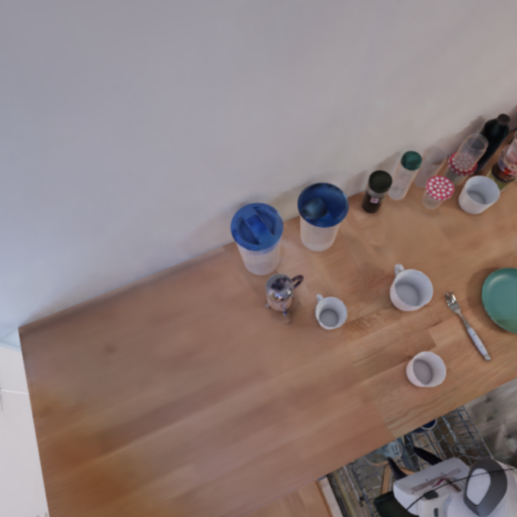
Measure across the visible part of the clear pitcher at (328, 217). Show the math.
Real span ~ 11.9 cm
Opposite edges: (300, 217), (345, 217)
Span in pixels = 345 - 300 = 45 px
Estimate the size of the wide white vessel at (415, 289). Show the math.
Real span ~ 10.9 cm
Opposite edges: (391, 285), (432, 293)
Span in pixels = sqrt((432 - 391)**2 + (293 - 285)**2) = 42 px
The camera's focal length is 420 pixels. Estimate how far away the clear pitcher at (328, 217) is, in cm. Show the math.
Depth = focal length * real span / span in pixels = 420 * 11.9 / 45 = 111.1 cm
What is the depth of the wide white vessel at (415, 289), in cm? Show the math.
Depth = focal length * real span / span in pixels = 420 * 10.9 / 42 = 109.0 cm
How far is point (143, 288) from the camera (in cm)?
122.3
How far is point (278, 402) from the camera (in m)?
1.086
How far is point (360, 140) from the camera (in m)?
1.068
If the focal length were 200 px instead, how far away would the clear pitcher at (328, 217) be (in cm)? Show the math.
Depth = focal length * real span / span in pixels = 200 * 11.9 / 45 = 52.9 cm
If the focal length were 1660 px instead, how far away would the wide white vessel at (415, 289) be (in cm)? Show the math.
Depth = focal length * real span / span in pixels = 1660 * 10.9 / 42 = 430.8 cm
